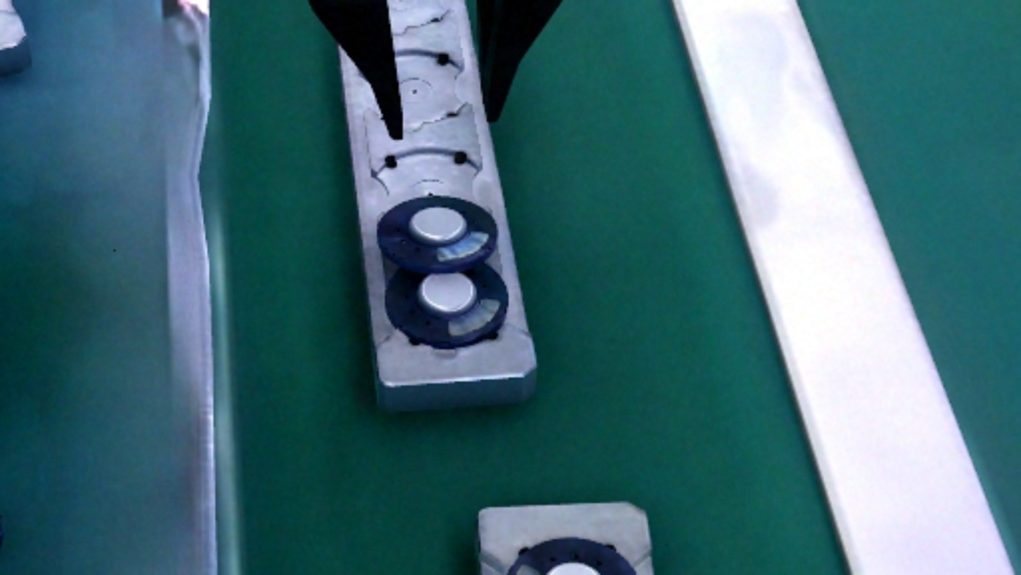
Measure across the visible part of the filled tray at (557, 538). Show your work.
Actual size ≈ 4.8 cm
Edges: (474, 538), (649, 538)
Size in the image = 649 - 474 = 175 px
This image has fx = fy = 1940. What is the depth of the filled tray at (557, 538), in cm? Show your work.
Distance = focal length × actual size / size in the image = 1940 × 4.8 / 175 = 53.2 cm
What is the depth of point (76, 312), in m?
0.59
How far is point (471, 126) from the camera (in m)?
0.64
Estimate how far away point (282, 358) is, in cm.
58.7
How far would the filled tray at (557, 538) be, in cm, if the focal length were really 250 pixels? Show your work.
Distance = focal length × actual size / size in the image = 250 × 4.8 / 175 = 6.9 cm
